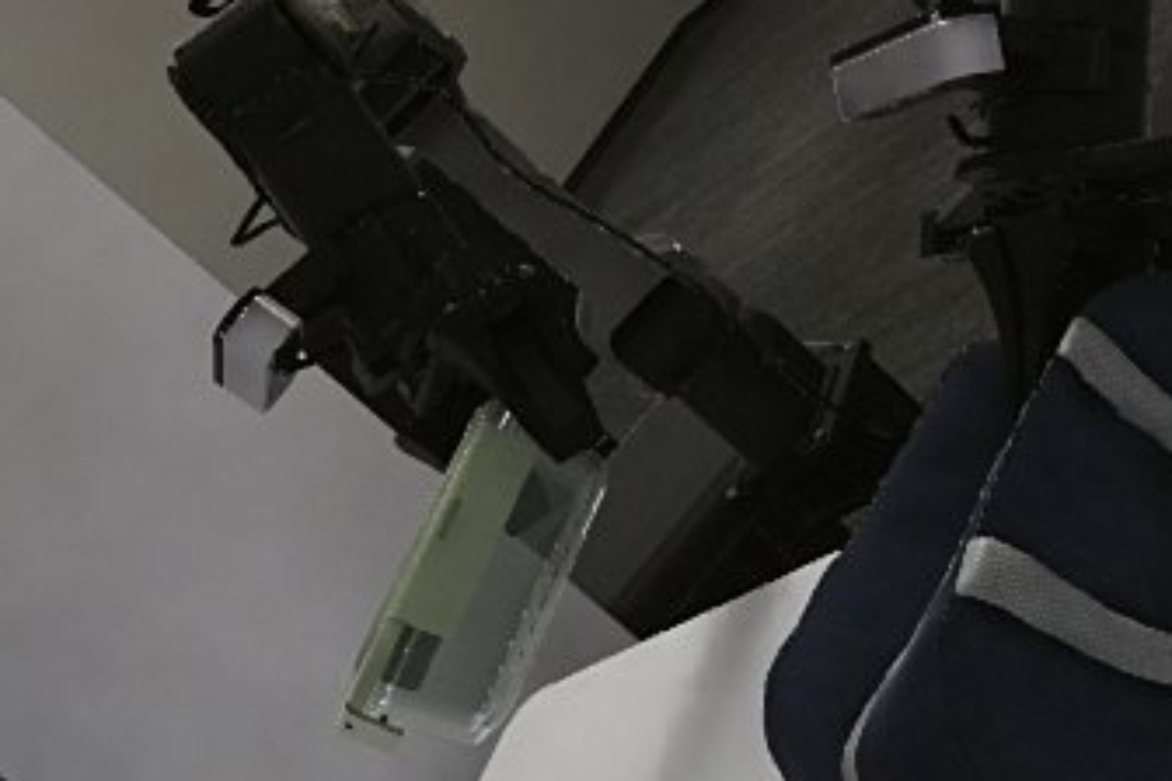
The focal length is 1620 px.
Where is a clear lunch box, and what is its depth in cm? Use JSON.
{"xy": [430, 702], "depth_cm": 60.8}
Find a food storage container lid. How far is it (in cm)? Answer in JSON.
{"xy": [497, 465], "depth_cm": 62.9}
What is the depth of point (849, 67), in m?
0.580
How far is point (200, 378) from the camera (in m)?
1.223
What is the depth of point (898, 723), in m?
0.469
